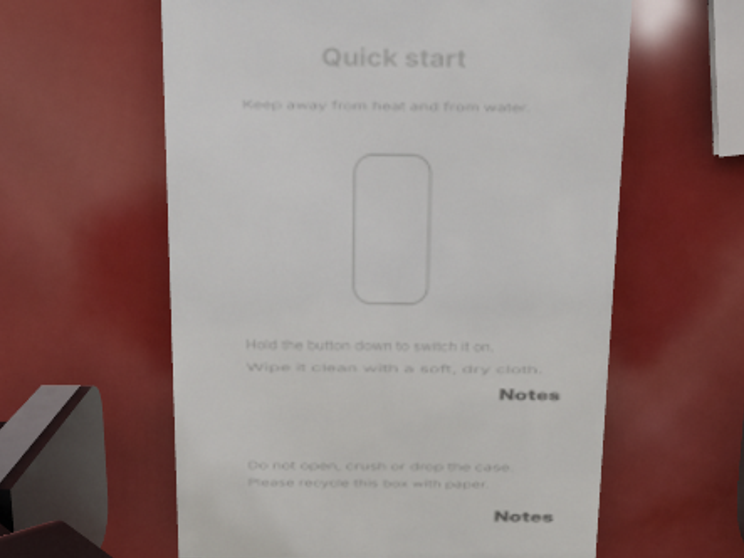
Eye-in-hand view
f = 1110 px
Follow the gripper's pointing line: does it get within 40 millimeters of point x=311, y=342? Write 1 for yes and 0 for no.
1
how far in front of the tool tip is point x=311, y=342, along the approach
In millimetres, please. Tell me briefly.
The along-axis distance from the fingertips to point x=311, y=342 works out to 27 millimeters.
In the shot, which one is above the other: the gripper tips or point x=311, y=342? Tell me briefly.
Point x=311, y=342 appears above the gripper tips in the shot.
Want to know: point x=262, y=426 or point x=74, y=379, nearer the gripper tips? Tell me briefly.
For point x=262, y=426 versus point x=74, y=379, the item nearer the tool tip is point x=262, y=426.
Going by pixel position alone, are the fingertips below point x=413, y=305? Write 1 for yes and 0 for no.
1.
